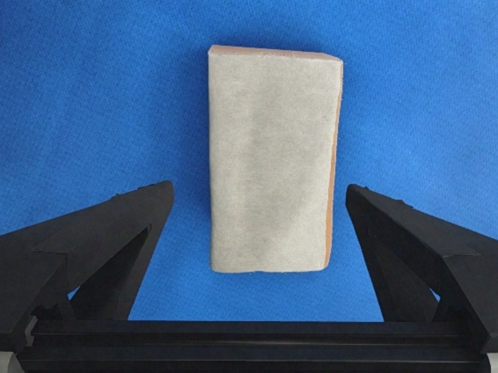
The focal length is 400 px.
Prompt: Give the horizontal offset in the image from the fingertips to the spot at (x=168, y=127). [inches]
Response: left: 2.0 in

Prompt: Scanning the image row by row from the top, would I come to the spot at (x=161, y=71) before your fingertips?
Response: yep

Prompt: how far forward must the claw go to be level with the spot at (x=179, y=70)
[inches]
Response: 2.6 in

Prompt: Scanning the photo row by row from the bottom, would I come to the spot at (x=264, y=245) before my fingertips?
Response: yep

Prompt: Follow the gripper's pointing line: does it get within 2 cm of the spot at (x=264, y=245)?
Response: nope

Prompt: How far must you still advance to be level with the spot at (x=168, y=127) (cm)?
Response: 5.9 cm

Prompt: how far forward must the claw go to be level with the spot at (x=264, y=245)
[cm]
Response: 1.1 cm

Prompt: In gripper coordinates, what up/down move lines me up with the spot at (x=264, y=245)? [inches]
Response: down: 1.5 in

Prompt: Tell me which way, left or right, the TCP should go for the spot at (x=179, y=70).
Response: left

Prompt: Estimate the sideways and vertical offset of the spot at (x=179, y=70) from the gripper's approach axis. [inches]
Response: left: 1.7 in and up: 1.2 in

